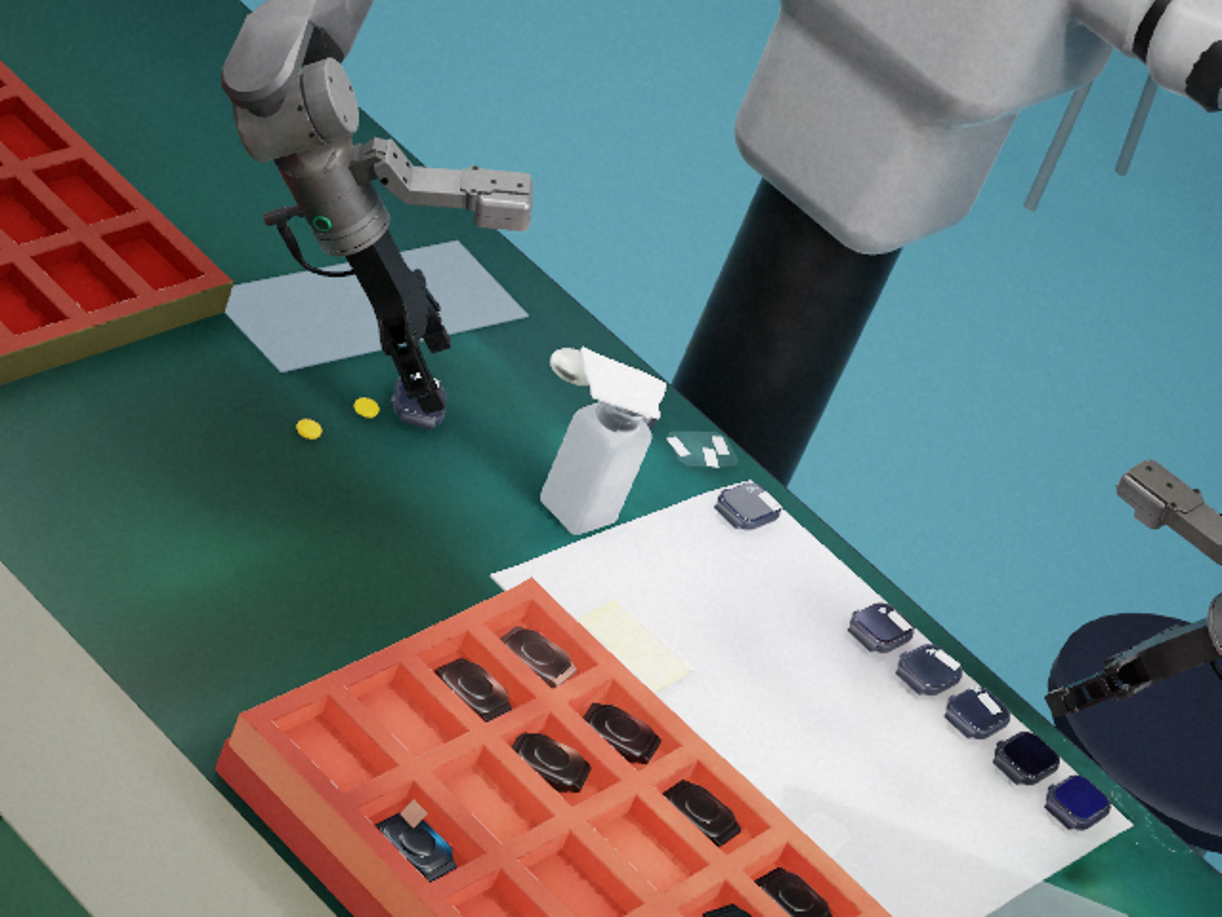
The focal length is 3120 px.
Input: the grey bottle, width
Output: Something like 0.2 feet.
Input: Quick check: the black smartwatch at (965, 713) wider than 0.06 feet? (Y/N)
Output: Y
